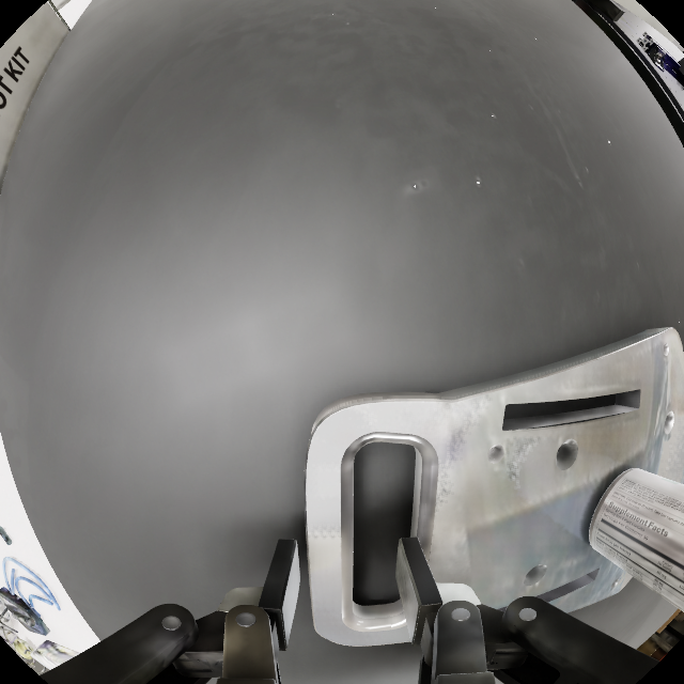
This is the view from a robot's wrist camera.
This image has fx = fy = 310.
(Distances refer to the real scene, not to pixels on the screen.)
distance the point at (595, 346) to the point at (374, 556): 6 inches.
the point at (595, 346) distance from lens: 5 inches.
sensor-to-point at (382, 302) distance: 5 inches.
